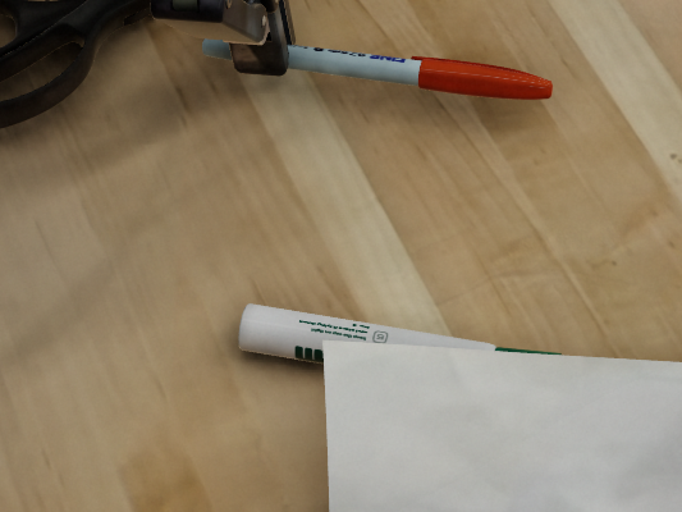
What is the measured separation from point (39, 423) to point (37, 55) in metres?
0.172

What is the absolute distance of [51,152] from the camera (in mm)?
820

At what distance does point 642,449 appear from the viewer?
70.7 centimetres

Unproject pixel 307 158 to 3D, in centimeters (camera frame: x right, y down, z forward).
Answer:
(-1.3, -3.8, 81.3)

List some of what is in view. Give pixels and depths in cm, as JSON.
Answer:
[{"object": "scissors", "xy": [73, 21], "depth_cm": 84.1}]

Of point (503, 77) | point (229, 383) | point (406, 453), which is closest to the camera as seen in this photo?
point (406, 453)

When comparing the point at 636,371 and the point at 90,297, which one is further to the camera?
the point at 90,297

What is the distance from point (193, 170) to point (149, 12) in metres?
0.086

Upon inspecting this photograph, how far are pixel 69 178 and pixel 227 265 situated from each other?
78 millimetres

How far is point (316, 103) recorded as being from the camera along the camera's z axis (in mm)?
830

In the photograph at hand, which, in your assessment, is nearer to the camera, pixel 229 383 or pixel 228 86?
pixel 229 383

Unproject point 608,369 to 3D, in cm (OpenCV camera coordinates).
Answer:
(9.2, 3.9, 71.2)

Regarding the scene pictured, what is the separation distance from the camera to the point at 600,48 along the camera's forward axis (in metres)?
0.841

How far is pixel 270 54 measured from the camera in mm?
810

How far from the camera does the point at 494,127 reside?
2.685 ft

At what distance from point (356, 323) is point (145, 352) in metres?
0.080

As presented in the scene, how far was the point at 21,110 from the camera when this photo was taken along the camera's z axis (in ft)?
2.690

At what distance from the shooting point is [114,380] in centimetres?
75.3
